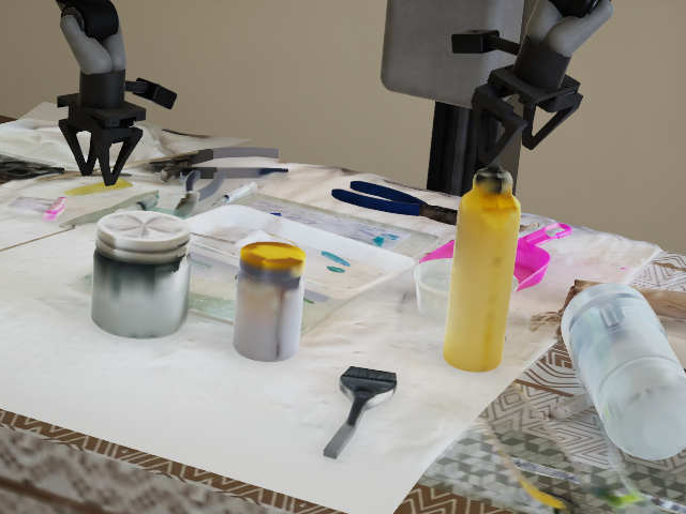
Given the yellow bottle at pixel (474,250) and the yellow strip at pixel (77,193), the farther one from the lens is the yellow strip.
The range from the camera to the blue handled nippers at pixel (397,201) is 7.7 feet.
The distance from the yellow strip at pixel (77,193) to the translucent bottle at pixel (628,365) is 2.8 feet.
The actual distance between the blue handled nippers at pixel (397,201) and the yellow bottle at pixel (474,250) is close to 1.7 feet.
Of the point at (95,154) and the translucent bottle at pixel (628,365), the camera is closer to the translucent bottle at pixel (628,365).
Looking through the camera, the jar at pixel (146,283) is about 6.2 feet away.
